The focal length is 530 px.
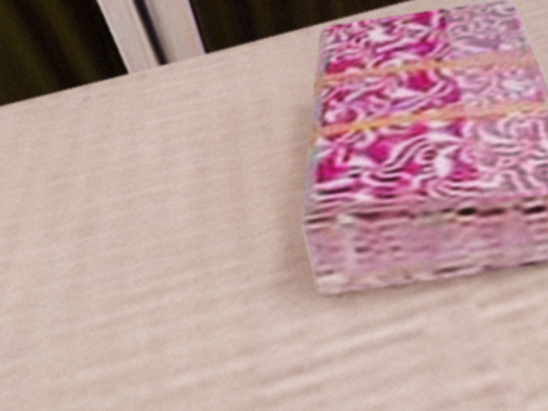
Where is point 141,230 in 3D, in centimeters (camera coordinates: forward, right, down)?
(15.9, -3.7, 0.8)

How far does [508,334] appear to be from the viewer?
4.21 inches

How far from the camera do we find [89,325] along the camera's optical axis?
13.5 cm

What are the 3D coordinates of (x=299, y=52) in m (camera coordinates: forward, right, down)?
(0.222, 0.012, -0.058)

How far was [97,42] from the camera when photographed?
0.417 metres

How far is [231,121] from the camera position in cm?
19.3

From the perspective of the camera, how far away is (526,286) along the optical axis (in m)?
0.115

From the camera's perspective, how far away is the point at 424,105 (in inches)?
5.34

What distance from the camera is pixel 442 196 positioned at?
109 mm

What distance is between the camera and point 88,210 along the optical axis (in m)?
0.171

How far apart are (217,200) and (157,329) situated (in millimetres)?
47

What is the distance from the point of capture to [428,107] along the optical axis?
0.135 m

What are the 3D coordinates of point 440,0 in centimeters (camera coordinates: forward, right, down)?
(23.3, 7.2, -8.4)

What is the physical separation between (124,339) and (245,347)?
1.21 inches

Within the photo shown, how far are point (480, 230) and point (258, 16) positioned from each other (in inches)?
14.08

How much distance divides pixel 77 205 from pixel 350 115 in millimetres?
91
